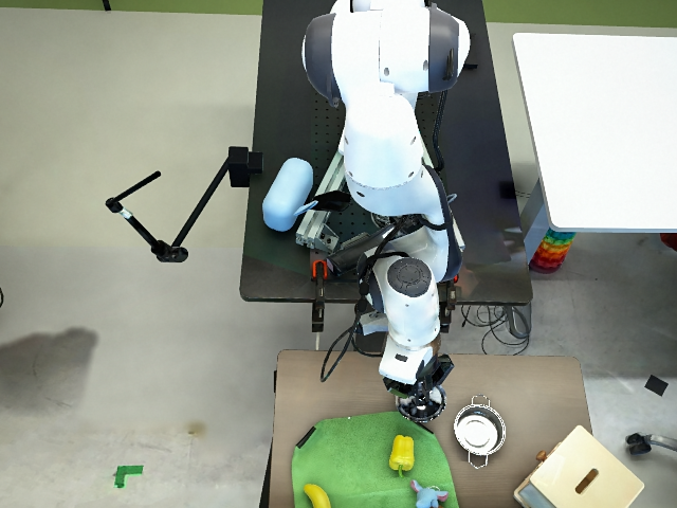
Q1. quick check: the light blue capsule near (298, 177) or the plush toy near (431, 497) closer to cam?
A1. plush toy

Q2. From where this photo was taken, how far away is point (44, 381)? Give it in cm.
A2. 208

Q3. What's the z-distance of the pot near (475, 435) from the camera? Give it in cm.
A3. 134

